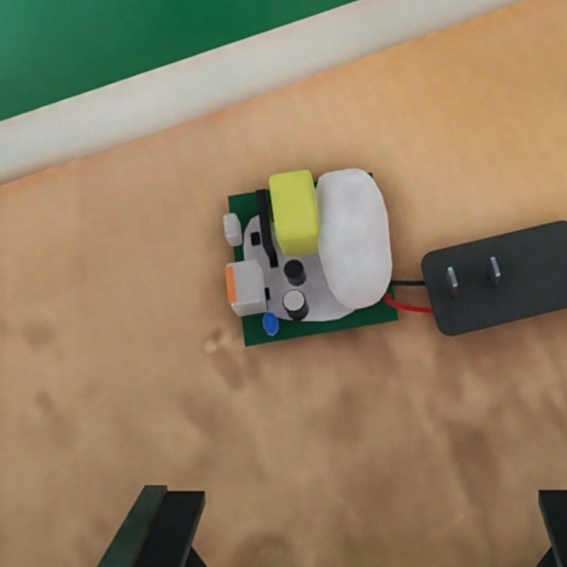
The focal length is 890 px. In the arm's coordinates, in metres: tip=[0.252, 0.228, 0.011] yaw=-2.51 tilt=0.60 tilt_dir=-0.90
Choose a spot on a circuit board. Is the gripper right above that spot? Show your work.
Circuit board: pixel (280, 239)
Going straight down, the gripper lands at: (379, 520)
Error right in the image ≈ -0.028 m
Error up in the image ≈ 0.075 m
Image right, in the arm's axes = (cos(yaw), sin(yaw)) = (cos(-2.51), sin(-2.51)) = (-0.807, -0.590)
Image up, in the arm's axes = (-sin(yaw), cos(yaw)) = (0.590, -0.807)
Move = error right × image right + error up × image up = -0.028 × (-0.807, -0.590) + 0.075 × (0.590, -0.807) = (0.067, -0.044) m
Target = tip + move = (0.252, 0.228) + (0.067, -0.044) = (0.319, 0.184) m
Distance to move = √(0.067² + (-0.044)²) = 0.080 m
Lined up (within 0.02 m)? 0.080 ≥ 0.02, so no
